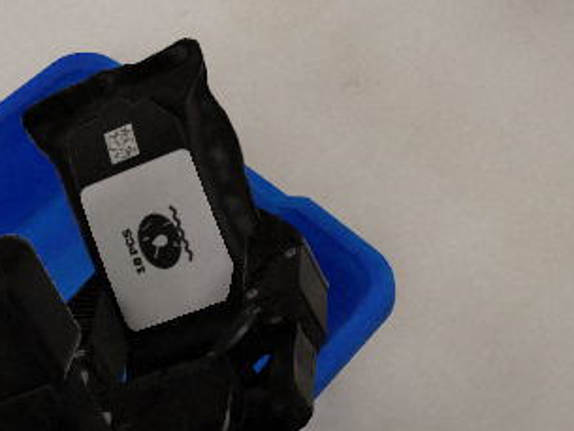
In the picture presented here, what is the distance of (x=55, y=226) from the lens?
33.19 inches

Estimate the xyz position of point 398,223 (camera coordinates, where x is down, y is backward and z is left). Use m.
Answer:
(0.004, -0.871, -0.065)

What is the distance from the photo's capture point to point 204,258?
0.59 m

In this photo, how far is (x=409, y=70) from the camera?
0.94 metres

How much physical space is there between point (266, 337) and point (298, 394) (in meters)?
0.04

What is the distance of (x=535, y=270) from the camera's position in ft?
2.83

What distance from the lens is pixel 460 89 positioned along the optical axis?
934 millimetres

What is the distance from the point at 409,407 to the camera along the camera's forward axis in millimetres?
803

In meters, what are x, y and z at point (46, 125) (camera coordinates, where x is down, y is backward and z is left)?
(-0.039, -0.618, 0.103)

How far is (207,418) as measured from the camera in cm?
47.6

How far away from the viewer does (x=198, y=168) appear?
1.923ft

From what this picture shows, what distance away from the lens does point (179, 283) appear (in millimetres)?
594

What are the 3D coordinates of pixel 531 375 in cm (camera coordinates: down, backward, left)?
(8.9, -82.2, -13.5)
